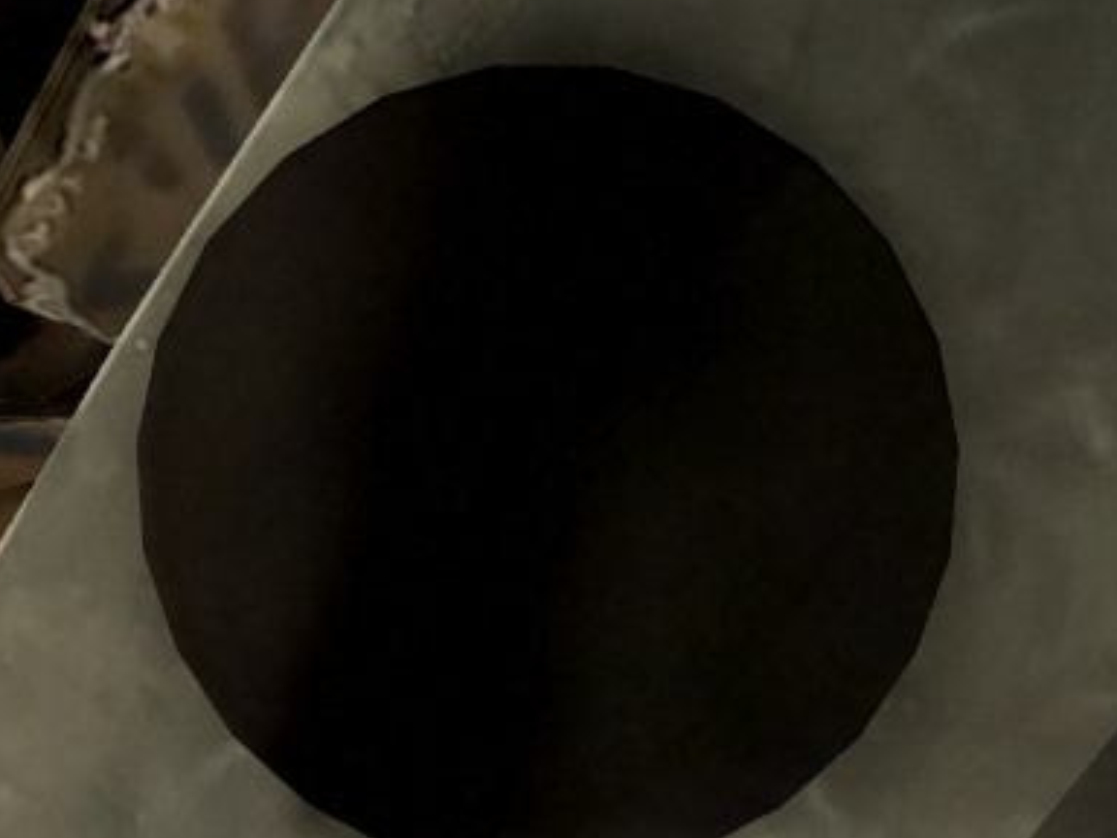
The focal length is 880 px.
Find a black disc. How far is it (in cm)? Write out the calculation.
Location: (397, 397)
Edges: (137, 453), (956, 488)
Apparent size = sqrt((956 - 137)^2 + (488 - 453)^2) = 820 px
Real size ≈ 8.9 cm
Distance from the camera = focal length * real size / apparent size = 880 * 8.9 / 820 = 9.6 cm
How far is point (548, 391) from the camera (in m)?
0.092
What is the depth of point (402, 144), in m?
0.090
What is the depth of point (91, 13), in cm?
21.6
